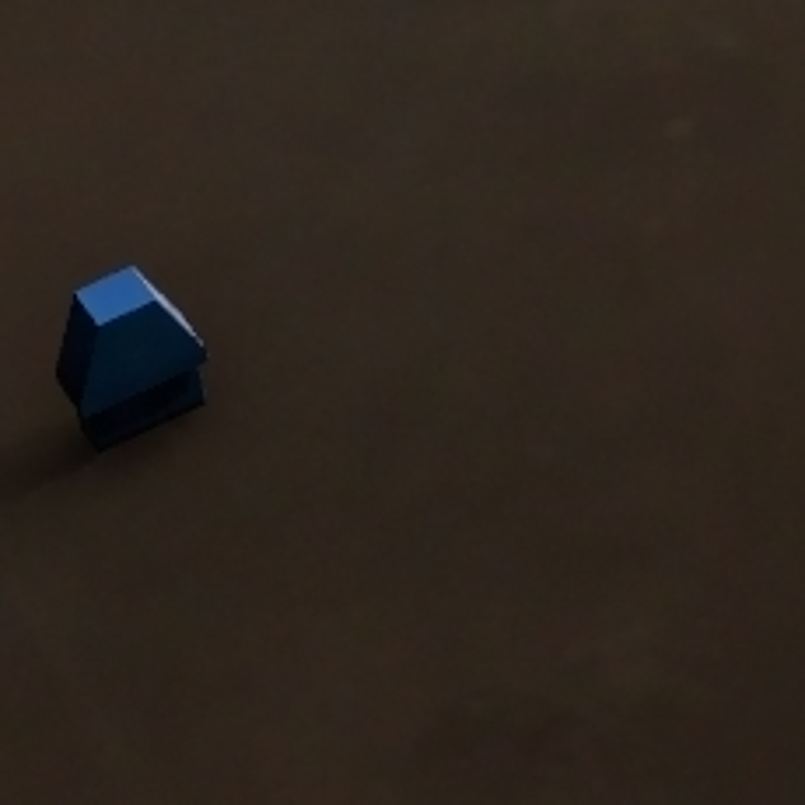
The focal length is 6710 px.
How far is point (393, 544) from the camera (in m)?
0.986
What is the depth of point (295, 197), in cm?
104.5
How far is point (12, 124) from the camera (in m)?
1.069
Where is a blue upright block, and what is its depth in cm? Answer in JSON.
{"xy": [106, 365], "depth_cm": 99.8}
